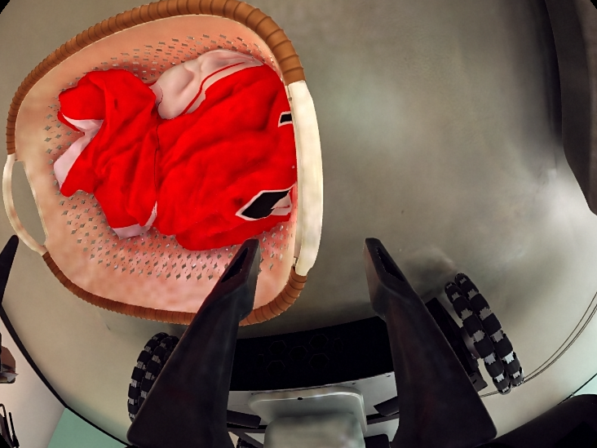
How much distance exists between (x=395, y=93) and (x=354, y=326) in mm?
315

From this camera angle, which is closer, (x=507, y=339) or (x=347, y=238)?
(x=507, y=339)

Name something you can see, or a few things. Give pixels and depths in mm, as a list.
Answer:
- laundry basket (126, 43): 116 mm
- red shirt (217, 175): 208 mm

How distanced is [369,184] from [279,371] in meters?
0.276

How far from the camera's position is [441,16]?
0.187m

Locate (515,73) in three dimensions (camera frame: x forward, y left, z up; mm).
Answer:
(203, -288, 201)

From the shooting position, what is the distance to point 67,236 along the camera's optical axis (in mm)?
205

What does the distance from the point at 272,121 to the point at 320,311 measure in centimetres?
30.4

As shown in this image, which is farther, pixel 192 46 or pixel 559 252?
pixel 559 252

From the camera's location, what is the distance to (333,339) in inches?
13.17

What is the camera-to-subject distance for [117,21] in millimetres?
86

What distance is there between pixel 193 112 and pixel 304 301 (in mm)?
305

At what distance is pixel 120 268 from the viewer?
0.234 metres

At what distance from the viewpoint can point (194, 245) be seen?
0.257 m

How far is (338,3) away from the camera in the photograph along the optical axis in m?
0.194

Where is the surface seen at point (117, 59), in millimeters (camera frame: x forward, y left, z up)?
(143, 153, 139)

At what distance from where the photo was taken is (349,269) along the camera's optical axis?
35.0 centimetres

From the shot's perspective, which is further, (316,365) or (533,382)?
(533,382)
